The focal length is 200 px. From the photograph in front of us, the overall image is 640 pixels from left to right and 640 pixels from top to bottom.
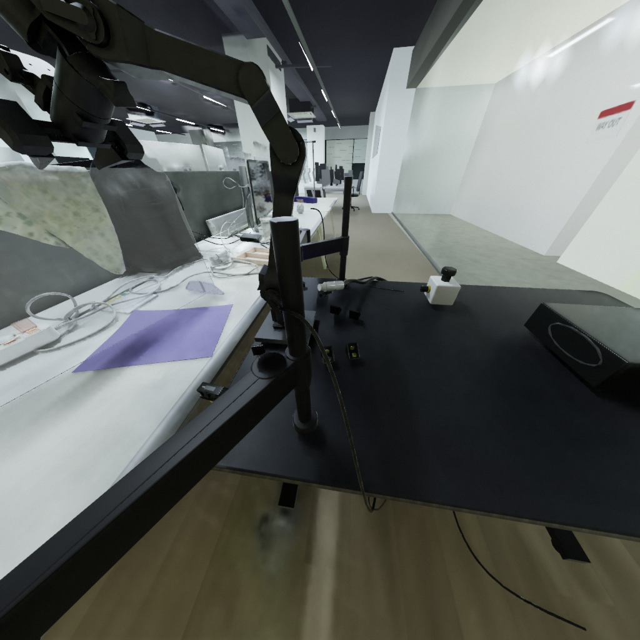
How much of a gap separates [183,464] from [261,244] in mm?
1302

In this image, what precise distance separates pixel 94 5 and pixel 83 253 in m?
0.436

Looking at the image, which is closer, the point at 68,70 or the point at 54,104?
the point at 68,70

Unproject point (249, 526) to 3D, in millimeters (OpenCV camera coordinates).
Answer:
(-278, 809, 771)

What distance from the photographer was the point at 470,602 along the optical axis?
0.632 meters

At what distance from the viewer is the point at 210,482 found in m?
0.883

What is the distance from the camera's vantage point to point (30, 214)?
397 mm

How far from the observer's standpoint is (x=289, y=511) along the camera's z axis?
80.4 cm

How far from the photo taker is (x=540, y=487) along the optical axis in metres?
0.290

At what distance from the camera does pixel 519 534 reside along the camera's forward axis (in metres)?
0.750

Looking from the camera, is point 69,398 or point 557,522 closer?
point 557,522

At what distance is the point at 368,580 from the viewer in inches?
26.29

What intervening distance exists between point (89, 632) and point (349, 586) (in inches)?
31.55

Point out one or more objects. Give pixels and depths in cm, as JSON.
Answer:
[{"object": "computer monitor", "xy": [259, 179], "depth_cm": 142.3}, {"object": "clear divider panel", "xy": [75, 295], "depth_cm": 47.6}, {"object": "cloth", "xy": [49, 196], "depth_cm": 41.5}, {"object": "purple sheet", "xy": [196, 333], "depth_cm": 59.4}]

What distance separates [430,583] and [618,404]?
0.800 metres

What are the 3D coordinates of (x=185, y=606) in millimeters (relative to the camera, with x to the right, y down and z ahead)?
(-429, 917, 630)

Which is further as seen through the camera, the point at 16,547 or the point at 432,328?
the point at 432,328

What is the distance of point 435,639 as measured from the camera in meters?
0.583
